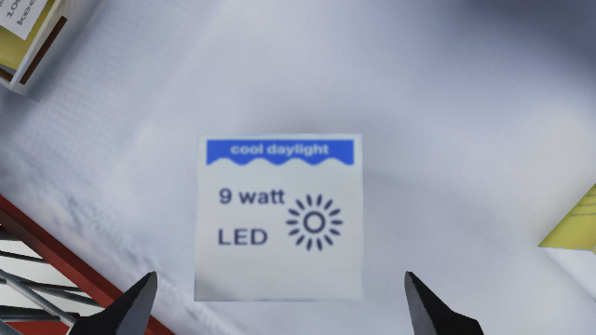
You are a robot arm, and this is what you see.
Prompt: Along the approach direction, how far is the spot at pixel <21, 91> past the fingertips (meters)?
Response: 0.111 m

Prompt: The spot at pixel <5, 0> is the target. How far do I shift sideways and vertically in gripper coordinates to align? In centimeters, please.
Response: left by 13.4 cm, up by 7.4 cm

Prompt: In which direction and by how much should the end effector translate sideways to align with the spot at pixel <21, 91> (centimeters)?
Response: left by 13.3 cm

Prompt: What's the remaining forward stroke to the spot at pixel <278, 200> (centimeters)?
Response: 1.3 cm

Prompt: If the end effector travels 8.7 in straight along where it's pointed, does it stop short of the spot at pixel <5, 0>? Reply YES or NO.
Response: NO

